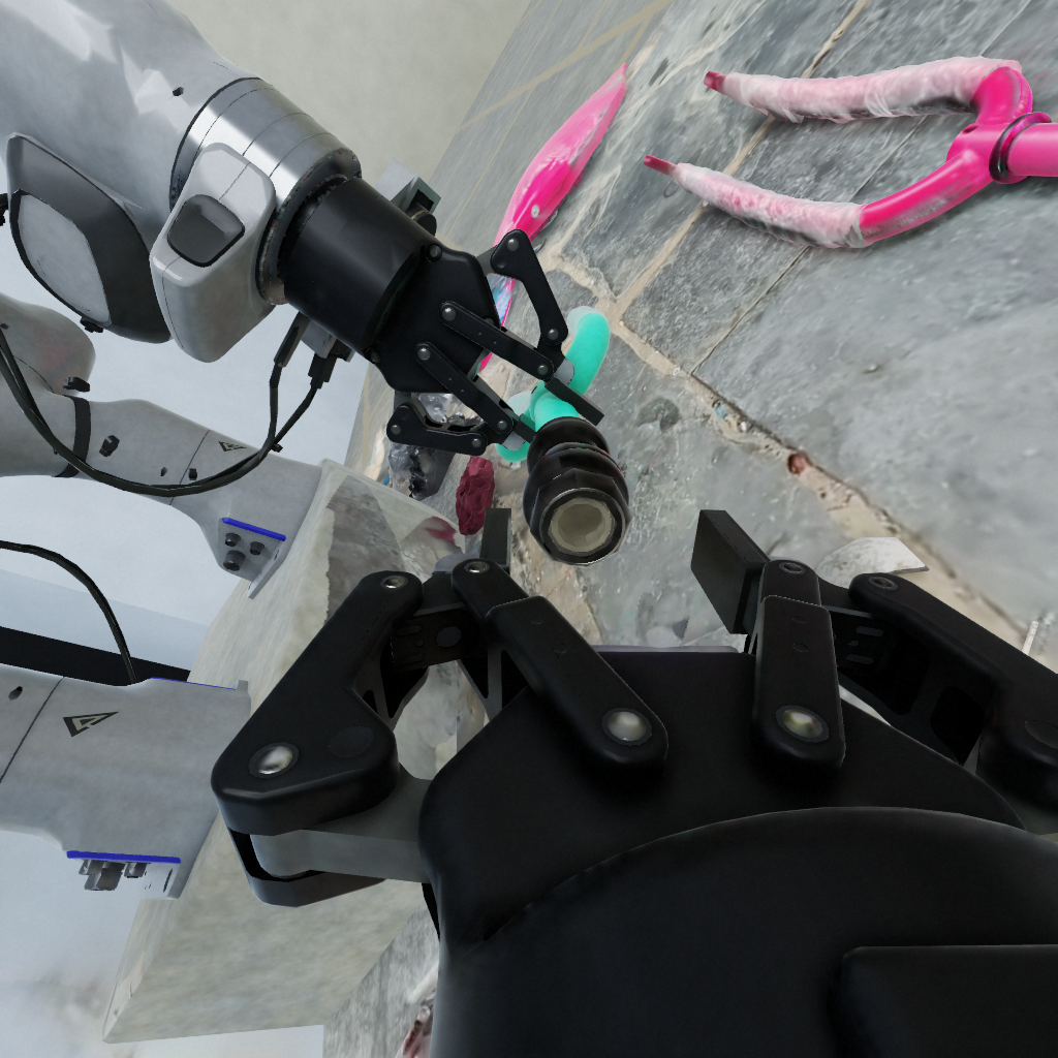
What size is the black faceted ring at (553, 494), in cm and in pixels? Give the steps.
True size ≈ 3.2 cm
Edges: (537, 543), (621, 495)
Size in the image = √((621 − 537)² + (543 − 495)²) = 97 px
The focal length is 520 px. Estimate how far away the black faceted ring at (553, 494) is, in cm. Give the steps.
Depth = focal length × true size / size in the image = 520 × 3.2 / 97 = 17.2 cm
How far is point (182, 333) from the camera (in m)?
0.239
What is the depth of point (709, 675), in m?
0.093
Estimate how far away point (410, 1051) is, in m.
0.416
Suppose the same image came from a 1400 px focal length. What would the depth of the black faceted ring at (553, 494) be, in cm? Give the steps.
Depth = focal length × true size / size in the image = 1400 × 3.2 / 97 = 46.2 cm
